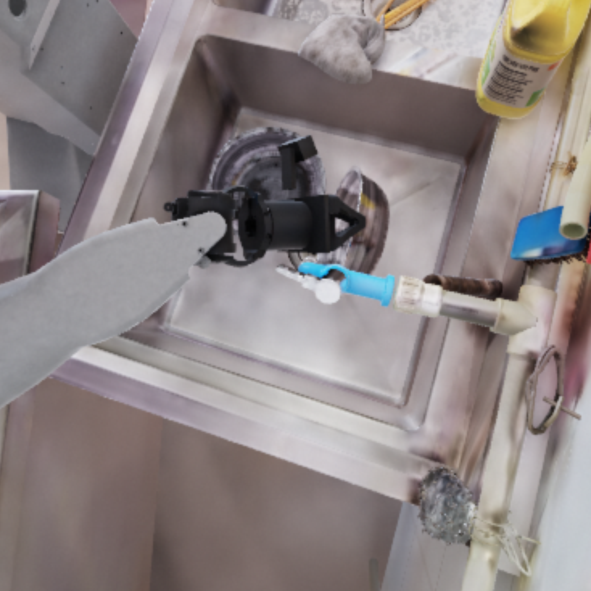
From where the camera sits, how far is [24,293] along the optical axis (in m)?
0.46

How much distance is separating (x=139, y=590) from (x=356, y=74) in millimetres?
1085

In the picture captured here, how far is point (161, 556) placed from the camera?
1.44 metres

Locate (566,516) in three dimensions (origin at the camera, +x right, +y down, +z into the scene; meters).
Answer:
(0.212, 0.168, 0.413)

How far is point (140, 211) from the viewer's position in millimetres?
725

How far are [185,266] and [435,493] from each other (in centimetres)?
33.9

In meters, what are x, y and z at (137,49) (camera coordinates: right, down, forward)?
(-0.230, -0.363, 0.710)

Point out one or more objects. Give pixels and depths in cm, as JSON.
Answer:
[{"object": "grey cloth", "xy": [338, 37], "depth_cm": 66.0}, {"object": "yellow dish soap jug", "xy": [561, 12], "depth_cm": 43.5}]

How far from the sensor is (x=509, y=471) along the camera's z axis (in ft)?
1.48

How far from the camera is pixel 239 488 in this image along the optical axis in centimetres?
143.1

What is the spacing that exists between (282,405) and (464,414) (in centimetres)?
22.0

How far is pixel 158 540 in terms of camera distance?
1.45m

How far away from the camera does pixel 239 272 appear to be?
35.79 inches

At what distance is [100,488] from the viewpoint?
0.95 m

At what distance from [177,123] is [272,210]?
29.7cm
